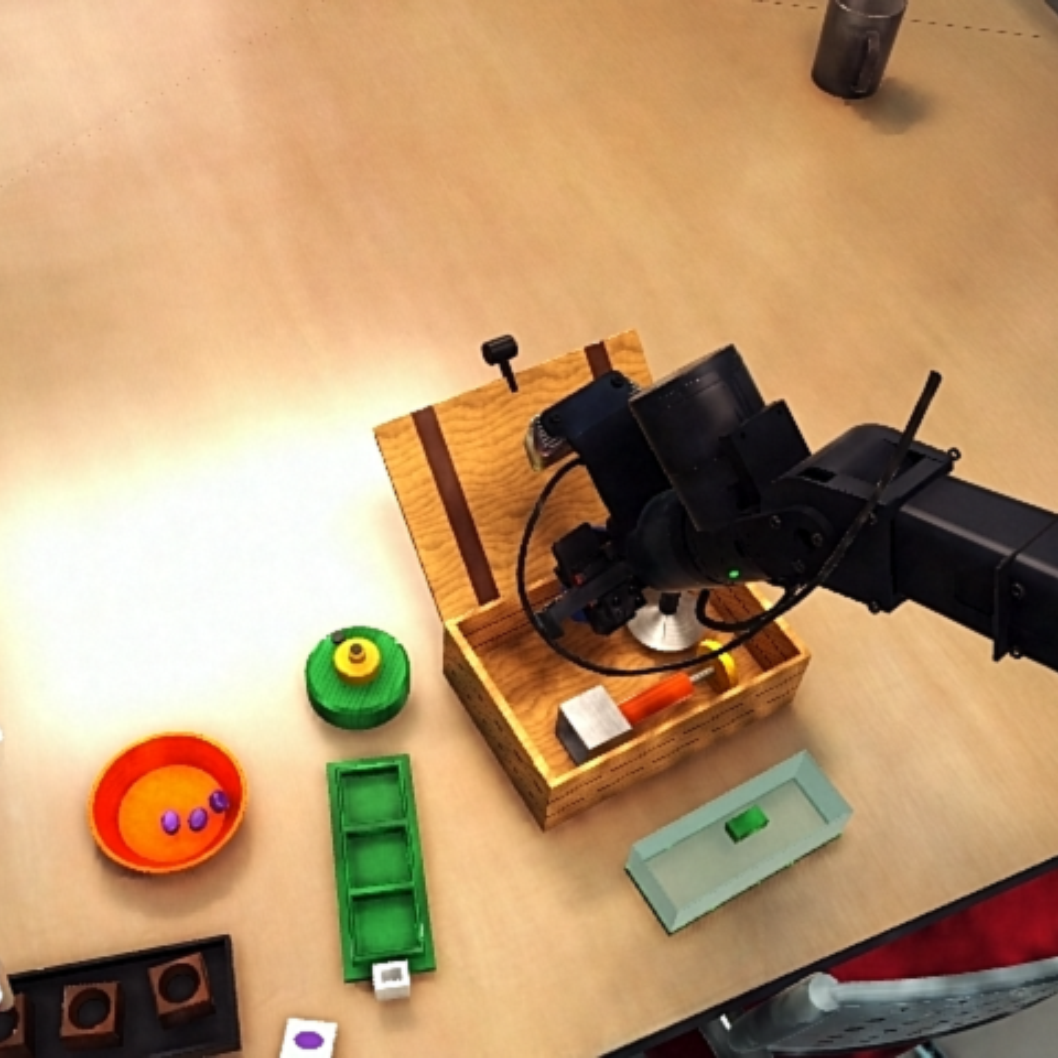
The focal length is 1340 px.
Set the gripper width for the tray at (364, 867): how wide is it in cm? Tell me briefly.
5.3 cm or so.

Can I get the width of the green disc at (373, 668) in cm? Answer in a sentence.
It measures about 6.8 cm.

Quick question, how long is the translucent rectangular lid at (688, 851) in cm? Tell me briefly.
14.1 cm, roughly.

i need the depth for the green disc at (373, 668)
I need it in cm. Tell me briefly.
Estimated at 88.2 cm.

